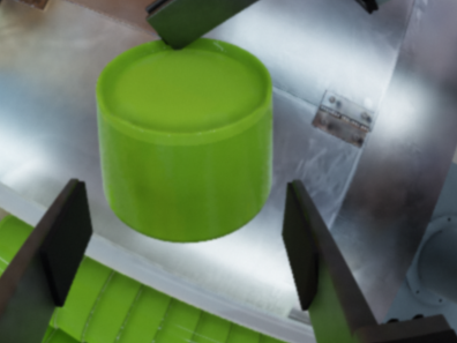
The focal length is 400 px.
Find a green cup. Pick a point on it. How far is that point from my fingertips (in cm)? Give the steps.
Where the fingertips would meet: at (184, 209), depth ≈ 17.7 cm
Green cup: at (174, 129), depth ≈ 18.3 cm
Forward = object depth - fingertip depth = 18.3 - 17.7 = 0.6 cm
Right of the fingertips ≈ -0.5 cm
Down from the fingertips ≈ -3.6 cm
Straight-line distance = √(forward² + right² + down²) = √(0.6² + (-0.5)² + (-3.6)²) = 3.7 cm
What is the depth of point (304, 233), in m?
0.139
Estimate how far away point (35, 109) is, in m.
0.401
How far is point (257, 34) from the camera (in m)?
0.399
